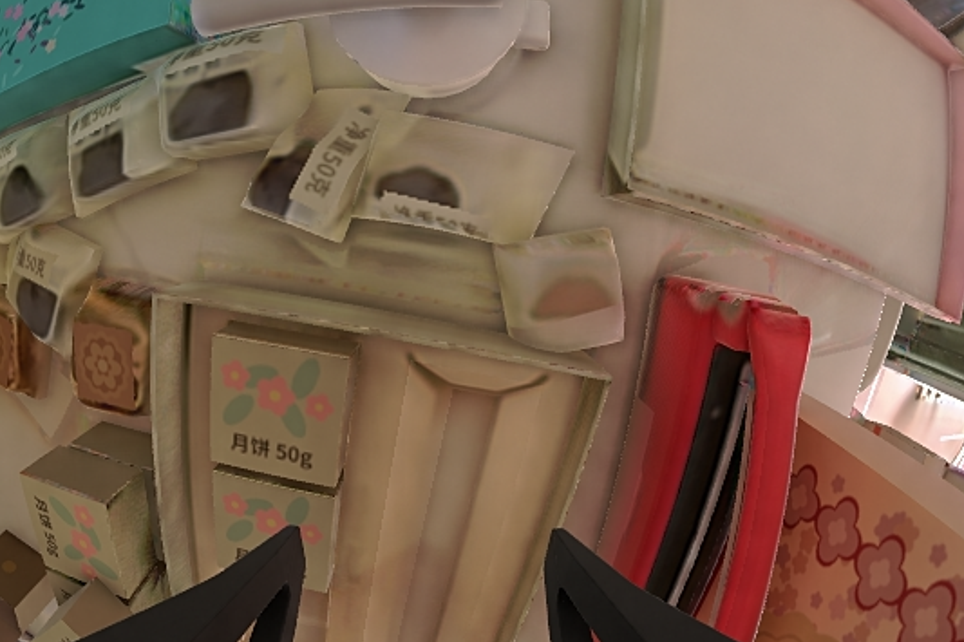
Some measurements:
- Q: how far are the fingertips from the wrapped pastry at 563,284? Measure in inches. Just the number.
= 8.1
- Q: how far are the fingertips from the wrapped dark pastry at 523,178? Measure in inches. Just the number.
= 9.6
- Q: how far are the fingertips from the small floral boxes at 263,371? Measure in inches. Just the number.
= 7.6
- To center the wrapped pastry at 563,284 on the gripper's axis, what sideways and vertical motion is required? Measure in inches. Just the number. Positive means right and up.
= 3.0, 1.0
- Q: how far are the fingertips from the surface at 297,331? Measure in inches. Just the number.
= 8.7
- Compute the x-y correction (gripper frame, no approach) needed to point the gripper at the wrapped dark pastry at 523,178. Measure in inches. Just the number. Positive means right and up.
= 2.2, 3.4
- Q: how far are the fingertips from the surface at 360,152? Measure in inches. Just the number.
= 9.2
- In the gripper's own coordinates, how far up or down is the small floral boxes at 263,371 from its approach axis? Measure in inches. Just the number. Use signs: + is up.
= -0.8
